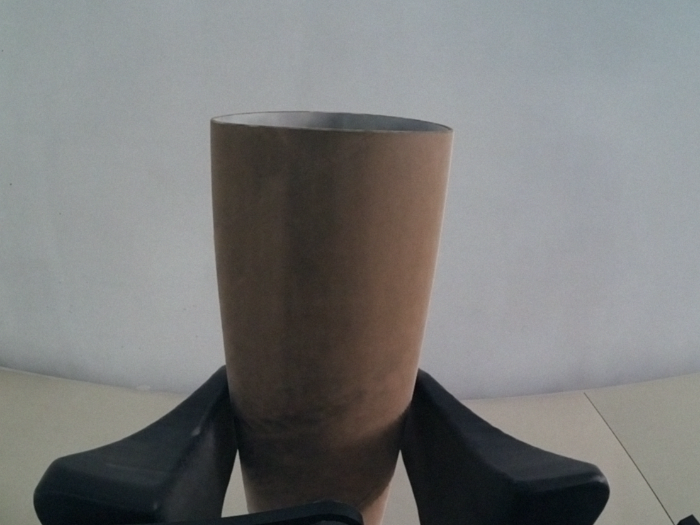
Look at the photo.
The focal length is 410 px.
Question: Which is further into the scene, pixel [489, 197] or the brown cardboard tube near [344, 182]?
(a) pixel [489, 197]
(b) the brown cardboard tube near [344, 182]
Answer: a

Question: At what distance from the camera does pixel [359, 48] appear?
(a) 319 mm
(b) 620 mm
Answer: a

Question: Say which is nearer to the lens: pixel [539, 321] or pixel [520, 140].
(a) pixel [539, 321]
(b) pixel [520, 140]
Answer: b

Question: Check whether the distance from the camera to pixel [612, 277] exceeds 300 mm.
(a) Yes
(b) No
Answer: a

